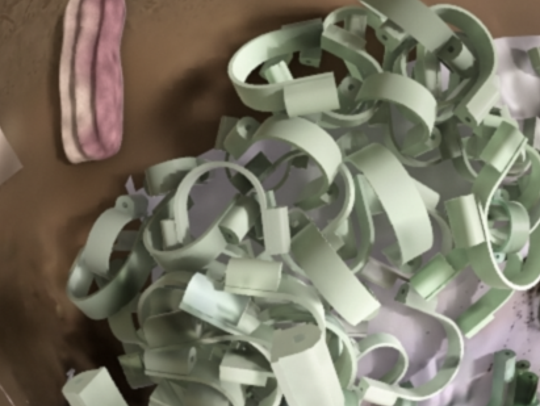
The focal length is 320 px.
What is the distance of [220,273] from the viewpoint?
222mm

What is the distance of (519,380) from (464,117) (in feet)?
0.905

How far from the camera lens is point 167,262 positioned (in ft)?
0.640

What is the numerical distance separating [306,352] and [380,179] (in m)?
0.116

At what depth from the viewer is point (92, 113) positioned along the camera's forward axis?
0.243 m

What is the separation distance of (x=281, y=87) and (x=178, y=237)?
112mm

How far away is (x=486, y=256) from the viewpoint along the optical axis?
0.588ft

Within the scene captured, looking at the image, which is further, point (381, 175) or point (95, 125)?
point (95, 125)

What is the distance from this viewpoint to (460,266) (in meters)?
0.204

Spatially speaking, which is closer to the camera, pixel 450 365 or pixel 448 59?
pixel 448 59

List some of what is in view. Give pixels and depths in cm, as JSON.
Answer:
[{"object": "green clip", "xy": [484, 90], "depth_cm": 16.1}]

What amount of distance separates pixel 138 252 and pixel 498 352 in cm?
35.1

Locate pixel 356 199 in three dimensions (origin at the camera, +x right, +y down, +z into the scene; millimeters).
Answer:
(66, -3, 239)

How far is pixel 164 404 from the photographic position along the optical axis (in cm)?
16.3

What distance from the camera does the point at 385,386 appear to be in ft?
0.751

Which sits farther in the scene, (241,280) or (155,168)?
(155,168)

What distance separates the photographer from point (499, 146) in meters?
0.164

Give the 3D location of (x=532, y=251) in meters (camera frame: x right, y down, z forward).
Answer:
(0.220, 0.038, 0.204)
